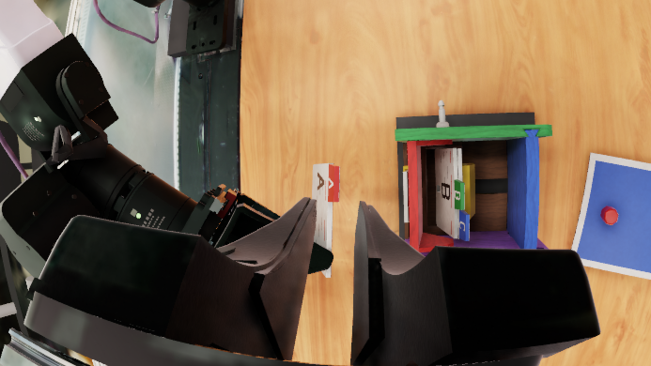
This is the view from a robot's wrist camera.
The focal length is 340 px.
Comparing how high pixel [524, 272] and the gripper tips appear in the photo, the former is lower.
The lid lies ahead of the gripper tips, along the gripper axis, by 9 cm.
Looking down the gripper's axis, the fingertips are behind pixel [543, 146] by 17 cm.
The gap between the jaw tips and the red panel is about 19 cm.
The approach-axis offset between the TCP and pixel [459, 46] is 27 cm.
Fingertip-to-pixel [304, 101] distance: 30 cm.
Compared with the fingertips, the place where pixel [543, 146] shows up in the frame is higher.
